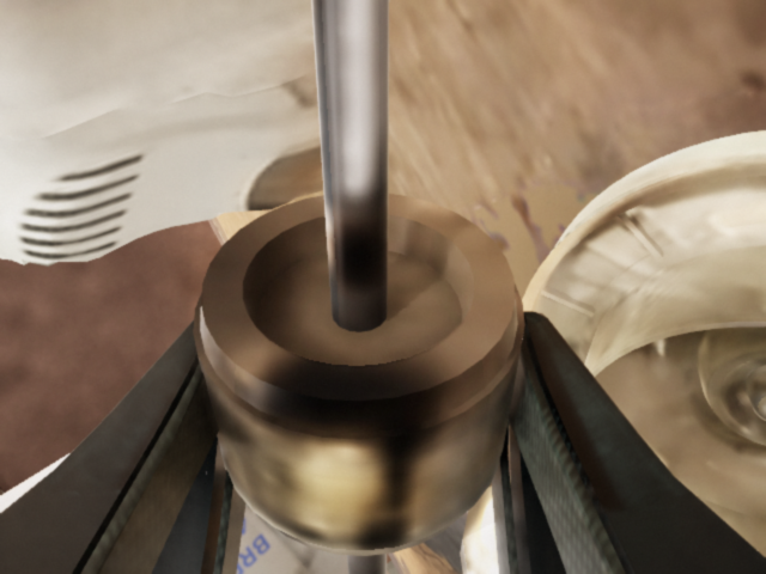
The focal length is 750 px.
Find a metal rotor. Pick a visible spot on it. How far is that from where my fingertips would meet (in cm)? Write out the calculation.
Where the fingertips would meet: pixel (365, 350), depth ≈ 10.0 cm
Metal rotor: pixel (330, 336), depth ≈ 8.5 cm
Forward = object depth − fingertip depth = 8.5 − 10.0 = -1.5 cm
Right of the fingertips ≈ -0.4 cm
Down from the fingertips ≈ -0.3 cm
Straight-line distance = √(forward² + right² + down²) = √((-1.5)² + (-0.4)² + (-0.3)²) = 1.6 cm
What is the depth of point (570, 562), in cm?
6.6
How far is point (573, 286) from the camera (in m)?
0.169
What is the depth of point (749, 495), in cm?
18.6
